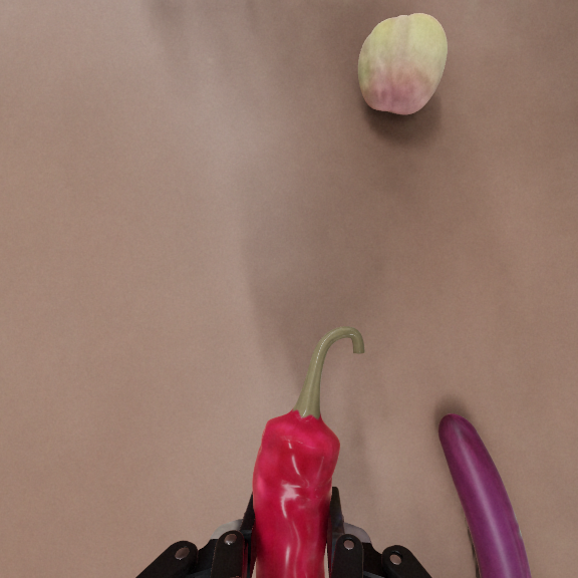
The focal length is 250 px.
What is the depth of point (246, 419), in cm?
25.5
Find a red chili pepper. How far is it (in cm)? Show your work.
Location: (285, 509)
Opposite edges: (261, 444), (338, 458)
Span in the image = √((338 - 261)² + (458 - 444)²) = 78 px
Physical span ≈ 3.9 cm
Distance from the camera = focal length × physical span / span in the image = 250 × 3.9 / 78 = 12.5 cm
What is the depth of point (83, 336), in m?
0.268
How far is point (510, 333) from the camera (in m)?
0.253
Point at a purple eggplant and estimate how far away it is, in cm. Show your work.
Location: (463, 452)
Opposite edges: (460, 504), (506, 490)
Span in the image = √((506 - 460)² + (504 - 490)²) = 48 px
Physical span ≈ 3.9 cm
Distance from the camera = focal length × physical span / span in the image = 250 × 3.9 / 48 = 20.3 cm
